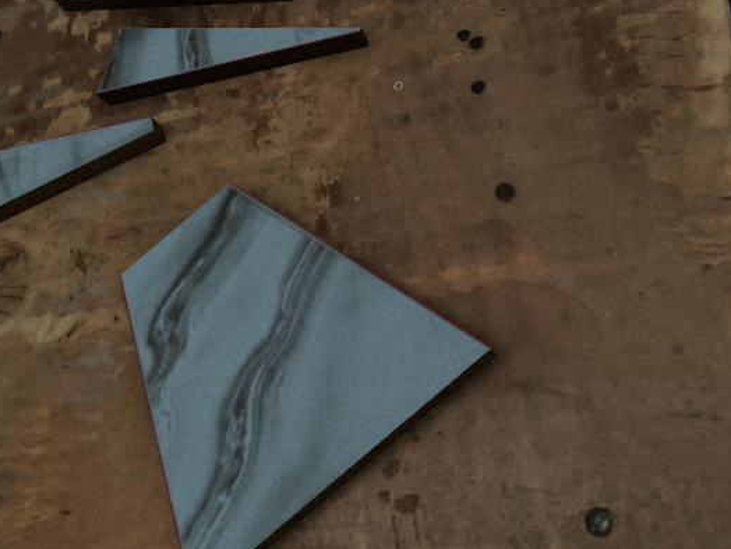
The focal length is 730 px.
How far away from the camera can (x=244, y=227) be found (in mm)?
486

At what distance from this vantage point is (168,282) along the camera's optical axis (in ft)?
1.609

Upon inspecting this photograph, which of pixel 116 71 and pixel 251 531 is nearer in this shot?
pixel 251 531

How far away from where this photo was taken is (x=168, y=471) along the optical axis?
44.0 centimetres

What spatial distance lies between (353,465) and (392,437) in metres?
0.027

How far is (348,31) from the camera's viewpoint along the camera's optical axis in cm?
51.8

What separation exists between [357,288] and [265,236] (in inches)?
3.03

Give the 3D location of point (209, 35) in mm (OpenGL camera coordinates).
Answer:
(-117, 180, -561)

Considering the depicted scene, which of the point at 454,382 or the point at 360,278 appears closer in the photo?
the point at 454,382

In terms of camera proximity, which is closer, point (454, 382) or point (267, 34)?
point (454, 382)

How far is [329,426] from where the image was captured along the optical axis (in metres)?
0.416

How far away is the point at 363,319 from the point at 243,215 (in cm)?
11.7

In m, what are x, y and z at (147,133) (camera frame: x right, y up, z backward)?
(-0.160, 0.103, -0.546)

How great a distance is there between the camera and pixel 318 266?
0.457m

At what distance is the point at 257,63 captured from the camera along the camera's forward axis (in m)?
0.545

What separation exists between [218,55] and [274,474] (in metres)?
0.311

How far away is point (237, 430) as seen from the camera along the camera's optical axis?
0.435 m

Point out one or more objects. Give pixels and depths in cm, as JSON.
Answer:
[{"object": "tapered marble offcut", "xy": [251, 49], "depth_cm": 54.2}]
